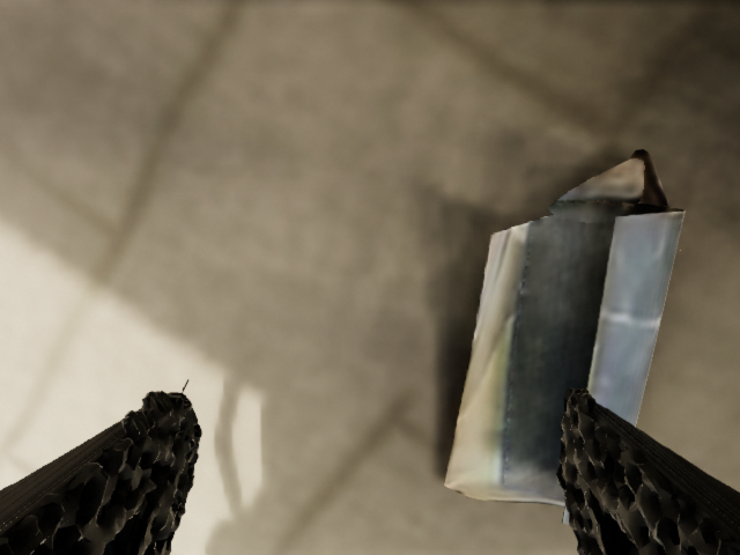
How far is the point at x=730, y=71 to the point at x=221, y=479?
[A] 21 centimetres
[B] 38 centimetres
A

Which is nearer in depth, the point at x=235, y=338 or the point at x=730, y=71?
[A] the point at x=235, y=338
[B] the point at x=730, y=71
B

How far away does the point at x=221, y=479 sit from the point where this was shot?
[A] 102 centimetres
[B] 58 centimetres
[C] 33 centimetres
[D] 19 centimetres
D

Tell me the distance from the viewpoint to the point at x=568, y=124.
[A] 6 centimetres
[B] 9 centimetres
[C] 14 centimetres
C

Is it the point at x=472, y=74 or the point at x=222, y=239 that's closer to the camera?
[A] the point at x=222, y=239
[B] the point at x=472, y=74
B

